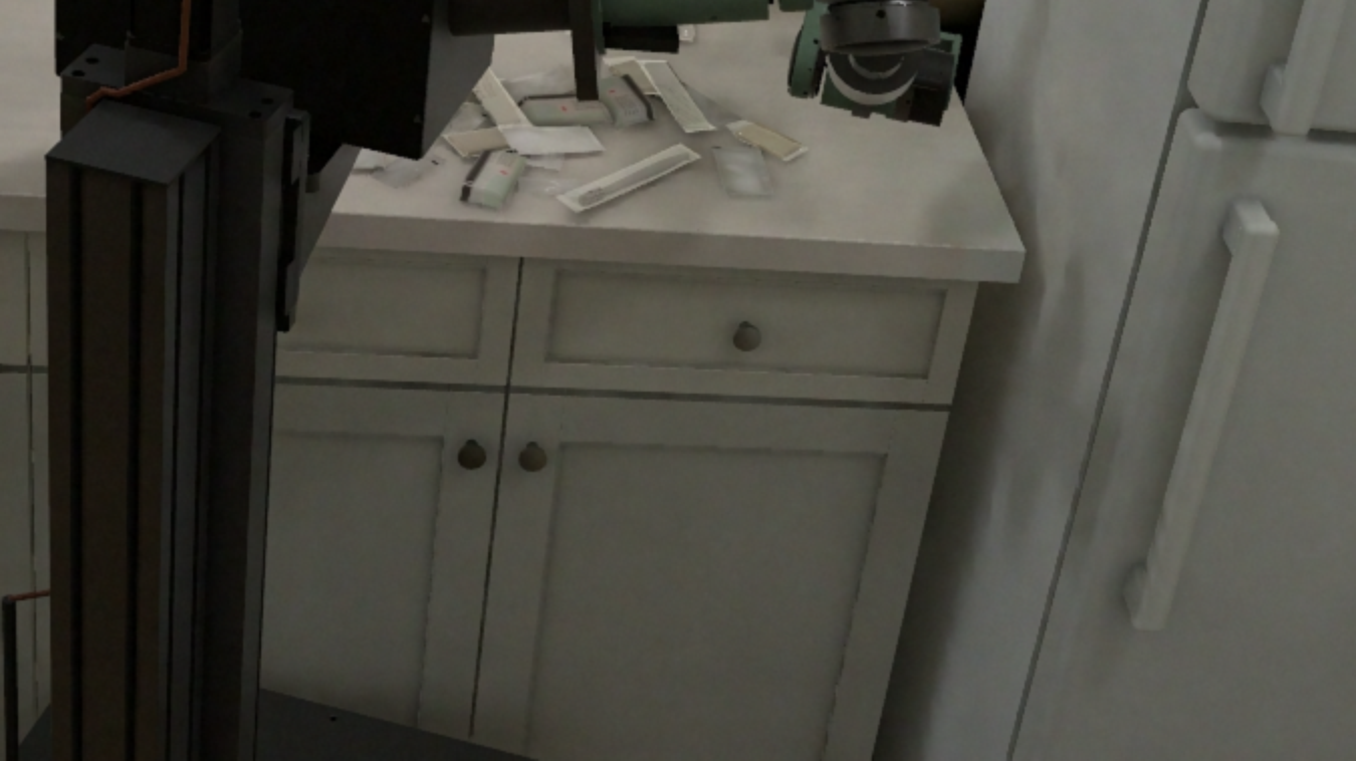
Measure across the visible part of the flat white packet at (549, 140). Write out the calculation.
Physical size ≈ 9.1 cm
Opposite edges: (506, 140), (596, 140)
Size in the image = 596 − 506 = 90 px
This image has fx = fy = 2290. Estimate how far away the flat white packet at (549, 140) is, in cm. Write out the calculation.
Depth = focal length × physical size ÷ size in the image = 2290 × 9.1 ÷ 90 = 231.5 cm
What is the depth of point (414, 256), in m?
2.148
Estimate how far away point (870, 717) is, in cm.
252.9
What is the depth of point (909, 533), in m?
2.400
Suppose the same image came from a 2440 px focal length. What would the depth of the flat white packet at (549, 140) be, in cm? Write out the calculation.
Depth = focal length × physical size ÷ size in the image = 2440 × 9.1 ÷ 90 = 246.7 cm
